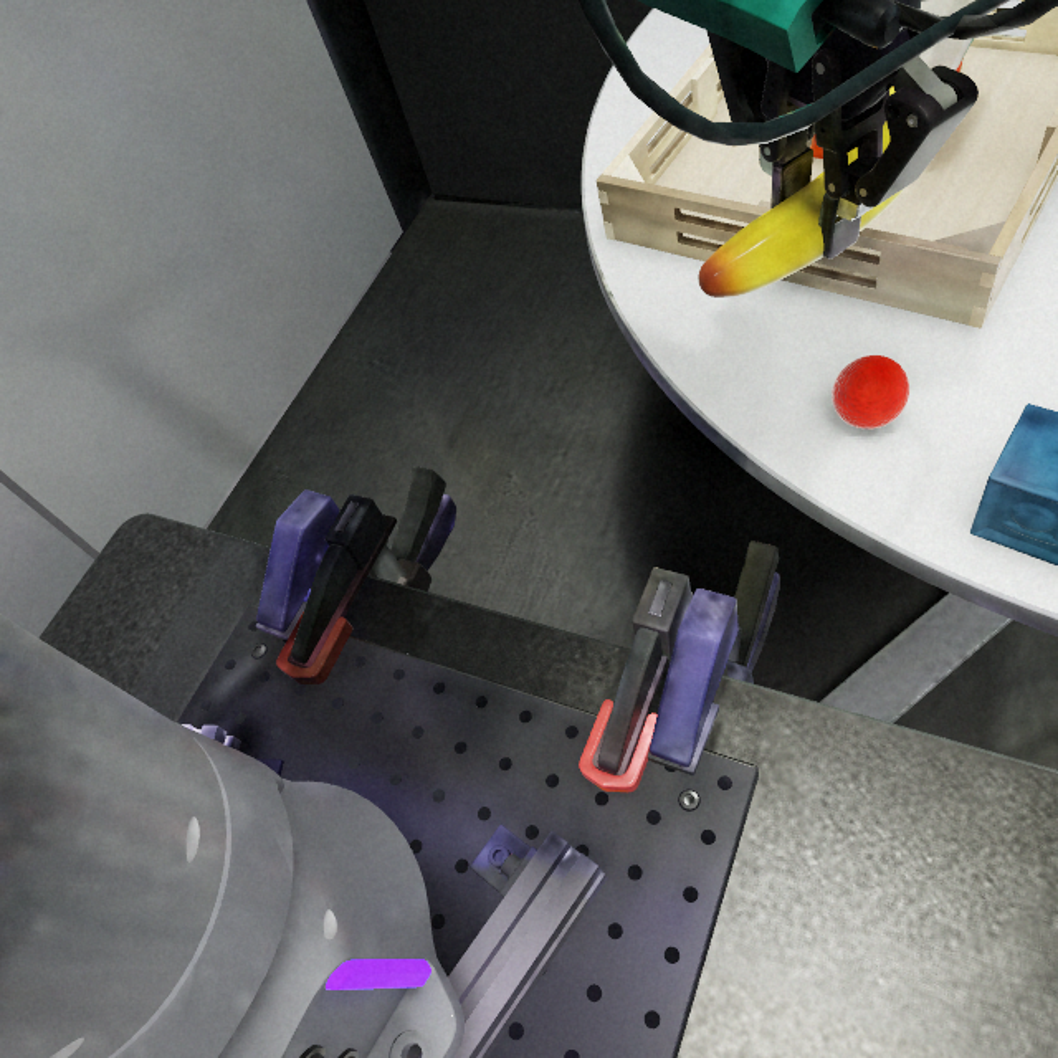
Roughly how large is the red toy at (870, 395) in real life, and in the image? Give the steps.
Physical span: about 4.2 cm
Edges: (870, 355), (870, 428)
Span in the image = 428 - 355 = 73 px
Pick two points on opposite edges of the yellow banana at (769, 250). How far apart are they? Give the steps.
Physical span: about 6.4 cm
Edges: (707, 294), (818, 217)
Span in the image = sqrt((818 - 707)^2 + (294 - 217)^2) = 135 px
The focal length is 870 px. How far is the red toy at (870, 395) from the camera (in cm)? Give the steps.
Distance from the camera = focal length * physical span / span in the image = 870 * 4.2 / 73 = 50.1 cm
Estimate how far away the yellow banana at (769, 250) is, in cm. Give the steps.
Distance from the camera = focal length * physical span / span in the image = 870 * 6.4 / 135 = 41.2 cm
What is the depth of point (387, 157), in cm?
186.8
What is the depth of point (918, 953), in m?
0.354
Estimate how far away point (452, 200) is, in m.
2.006
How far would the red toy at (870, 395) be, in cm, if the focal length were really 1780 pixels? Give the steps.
Distance from the camera = focal length * physical span / span in the image = 1780 * 4.2 / 73 = 102.4 cm
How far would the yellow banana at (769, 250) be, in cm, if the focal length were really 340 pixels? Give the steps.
Distance from the camera = focal length * physical span / span in the image = 340 * 6.4 / 135 = 16.1 cm
